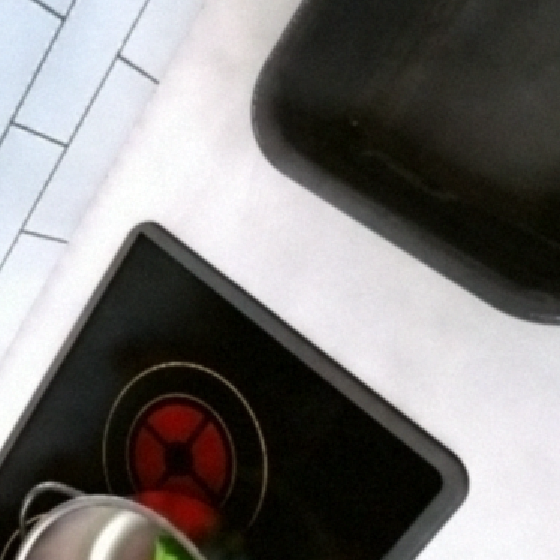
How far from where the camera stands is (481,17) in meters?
0.330

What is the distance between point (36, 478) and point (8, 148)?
17.8 centimetres

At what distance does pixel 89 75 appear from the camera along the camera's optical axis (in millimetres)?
288

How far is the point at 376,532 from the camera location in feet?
0.848

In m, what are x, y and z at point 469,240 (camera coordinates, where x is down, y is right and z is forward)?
(-0.017, 0.079, 0.295)

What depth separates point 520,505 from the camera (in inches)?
9.64

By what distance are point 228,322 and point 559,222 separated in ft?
0.496

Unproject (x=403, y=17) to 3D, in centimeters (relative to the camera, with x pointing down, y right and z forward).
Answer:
(-12.8, 5.7, 33.2)

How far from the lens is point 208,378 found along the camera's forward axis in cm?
29.4

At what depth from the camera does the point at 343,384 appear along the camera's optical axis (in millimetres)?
270

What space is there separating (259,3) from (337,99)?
61 mm

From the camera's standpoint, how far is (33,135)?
0.281 meters

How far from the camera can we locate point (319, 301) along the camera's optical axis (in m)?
0.282

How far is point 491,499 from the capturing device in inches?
9.78

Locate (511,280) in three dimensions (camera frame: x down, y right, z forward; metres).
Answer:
(0.001, 0.083, 0.256)
